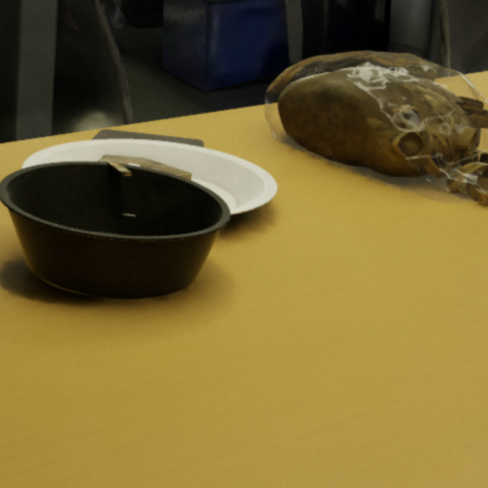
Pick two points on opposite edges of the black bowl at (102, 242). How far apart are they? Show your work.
Real span ≈ 15.5 cm
Edge pixels: (10, 215), (213, 244)
Apparent span = √((213 − 10)² + (244 − 215)²) = 205 px
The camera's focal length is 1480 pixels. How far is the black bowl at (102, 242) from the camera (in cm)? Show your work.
Distance = focal length × real span ÷ apparent span = 1480 × 15.5 ÷ 205 = 111.9 cm
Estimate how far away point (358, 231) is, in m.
1.31
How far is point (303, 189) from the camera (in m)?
1.41
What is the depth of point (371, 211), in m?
1.36
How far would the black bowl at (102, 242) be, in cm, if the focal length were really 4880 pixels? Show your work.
Distance = focal length × real span ÷ apparent span = 4880 × 15.5 ÷ 205 = 369.0 cm
